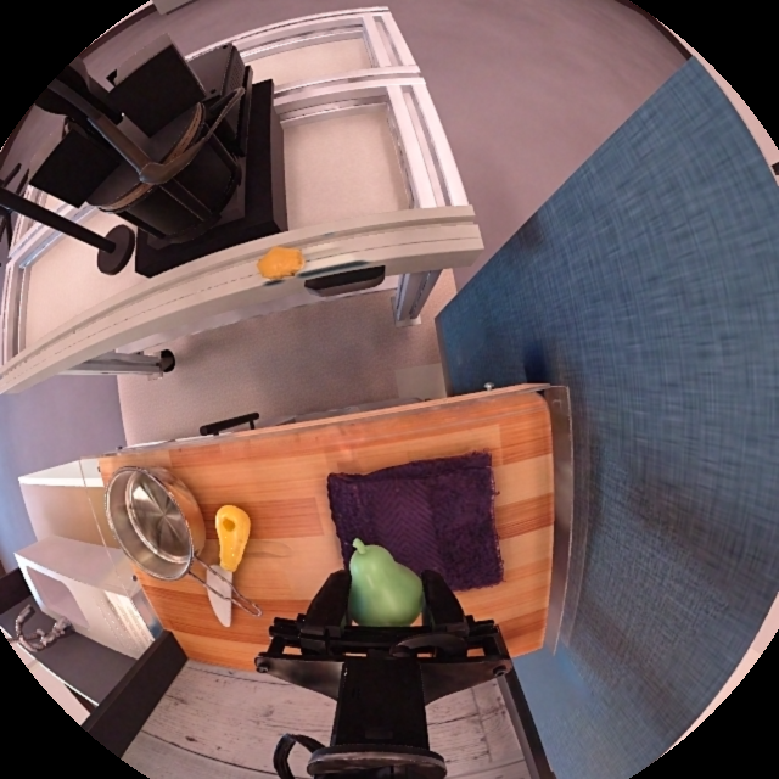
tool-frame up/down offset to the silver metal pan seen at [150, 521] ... down: 1.0 cm
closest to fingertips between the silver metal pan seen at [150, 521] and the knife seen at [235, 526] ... knife
